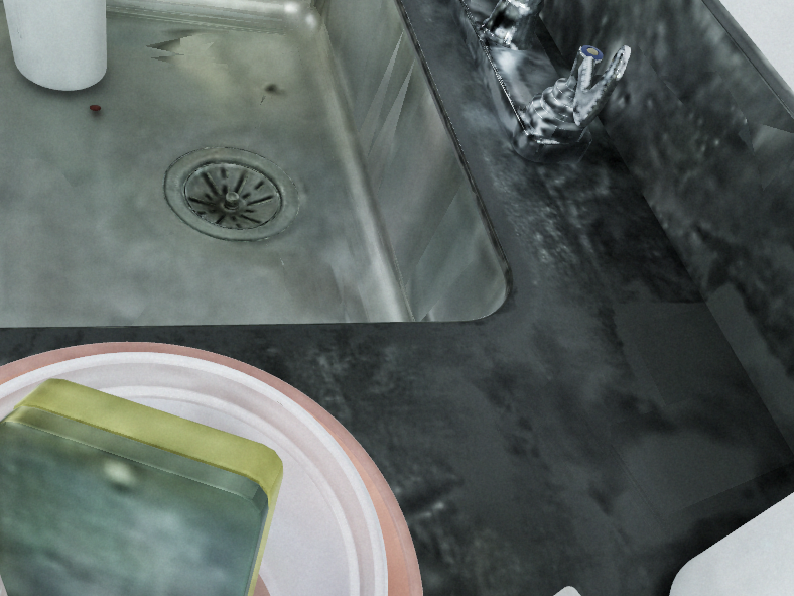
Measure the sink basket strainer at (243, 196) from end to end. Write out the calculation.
Real span ≈ 8.0 cm
Opposite edges: (185, 196), (277, 196)
Apparent span = 277 - 185 = 92 px
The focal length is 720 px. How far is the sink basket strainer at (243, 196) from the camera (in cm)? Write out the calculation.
Distance from the camera = focal length * real span / apparent span = 720 * 8.0 / 92 = 62.6 cm
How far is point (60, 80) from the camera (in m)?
0.61
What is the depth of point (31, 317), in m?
0.49
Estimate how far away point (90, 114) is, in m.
0.62
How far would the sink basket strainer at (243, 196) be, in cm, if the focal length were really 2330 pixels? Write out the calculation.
Distance from the camera = focal length * real span / apparent span = 2330 * 8.0 / 92 = 202.6 cm
